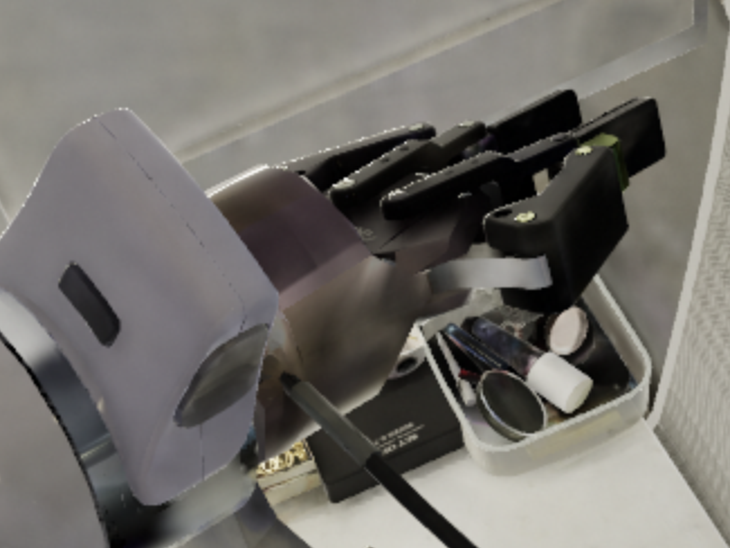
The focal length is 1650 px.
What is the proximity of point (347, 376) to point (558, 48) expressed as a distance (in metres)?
0.35

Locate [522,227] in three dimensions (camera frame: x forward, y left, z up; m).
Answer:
(0.442, -0.042, 0.012)

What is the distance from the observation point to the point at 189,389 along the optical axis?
38.1cm

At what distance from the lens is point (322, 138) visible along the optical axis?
2.410 ft

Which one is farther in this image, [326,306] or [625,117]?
[625,117]

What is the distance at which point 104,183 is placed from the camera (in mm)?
379

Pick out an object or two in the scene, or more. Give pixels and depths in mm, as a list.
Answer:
- jewellery trays (297,472): 1226 mm
- translucent plastic bin (578,427): 1225 mm
- round compact (511,391): 1240 mm
- white cylinder (551,367): 1240 mm

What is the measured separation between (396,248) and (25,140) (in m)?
0.26

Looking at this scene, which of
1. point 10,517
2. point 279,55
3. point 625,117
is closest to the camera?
point 10,517

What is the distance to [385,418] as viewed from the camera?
1252 mm

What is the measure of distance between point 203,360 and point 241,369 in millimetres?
21

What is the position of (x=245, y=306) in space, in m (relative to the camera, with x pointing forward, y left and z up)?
(0.369, 0.026, -0.007)

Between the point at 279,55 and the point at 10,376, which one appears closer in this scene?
the point at 10,376

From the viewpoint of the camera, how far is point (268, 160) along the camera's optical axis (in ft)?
2.40

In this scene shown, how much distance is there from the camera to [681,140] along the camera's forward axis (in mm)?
994

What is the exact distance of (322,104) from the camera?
718mm

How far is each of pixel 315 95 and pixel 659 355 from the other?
23.58 inches

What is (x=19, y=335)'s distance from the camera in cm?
39.9
